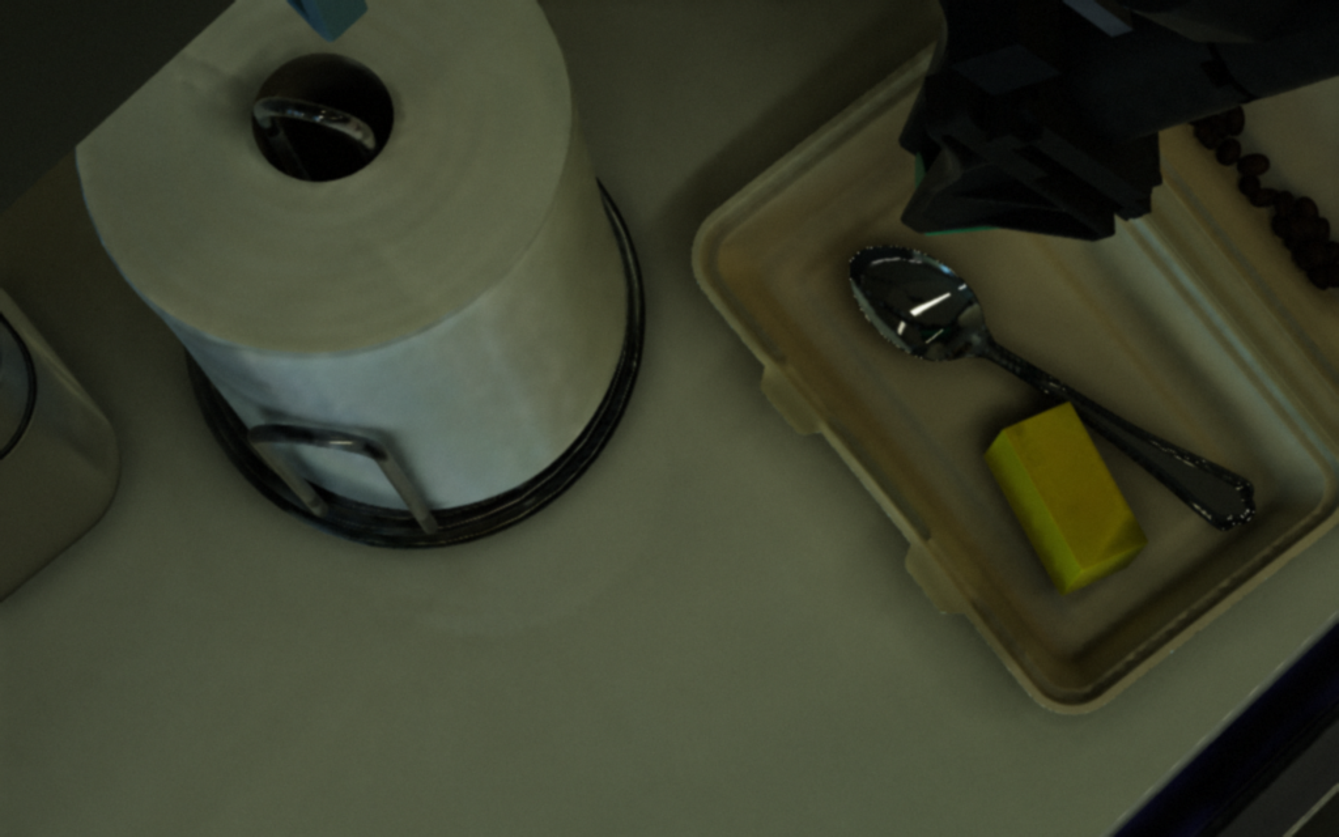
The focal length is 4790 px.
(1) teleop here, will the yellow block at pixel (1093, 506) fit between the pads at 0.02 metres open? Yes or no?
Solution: No.
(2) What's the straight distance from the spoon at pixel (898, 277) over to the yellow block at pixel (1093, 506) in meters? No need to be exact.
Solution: 0.1 metres.
